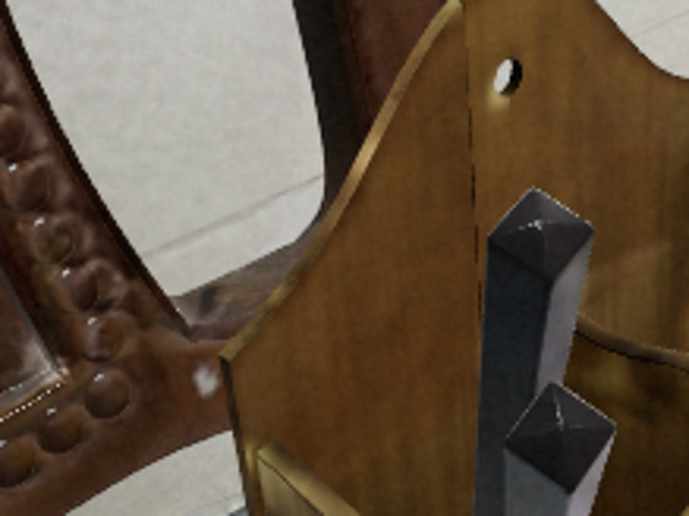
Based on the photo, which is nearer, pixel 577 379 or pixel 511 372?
pixel 511 372

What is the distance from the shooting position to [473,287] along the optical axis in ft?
0.828

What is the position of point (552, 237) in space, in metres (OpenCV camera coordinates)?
(0.017, -0.002, 0.102)

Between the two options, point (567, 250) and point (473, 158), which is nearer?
point (567, 250)

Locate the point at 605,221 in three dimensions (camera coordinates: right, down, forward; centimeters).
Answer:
(5.9, -0.8, 27.7)

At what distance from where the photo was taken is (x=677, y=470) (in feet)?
0.797

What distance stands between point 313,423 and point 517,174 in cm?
6.3

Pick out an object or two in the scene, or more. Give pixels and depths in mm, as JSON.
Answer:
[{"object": "black chopstick", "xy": [555, 457], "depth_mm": 101}]

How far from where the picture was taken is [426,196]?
23.2cm

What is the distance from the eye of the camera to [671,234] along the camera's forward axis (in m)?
0.299

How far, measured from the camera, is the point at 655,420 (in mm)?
242

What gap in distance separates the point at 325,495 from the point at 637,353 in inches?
2.64

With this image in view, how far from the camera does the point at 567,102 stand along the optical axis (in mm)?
251

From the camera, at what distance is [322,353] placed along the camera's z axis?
0.229 meters

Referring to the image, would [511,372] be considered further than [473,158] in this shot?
No

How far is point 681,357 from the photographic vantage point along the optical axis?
0.233 metres

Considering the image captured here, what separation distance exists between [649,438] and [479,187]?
0.060 metres

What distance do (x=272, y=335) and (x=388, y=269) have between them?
1.07 inches
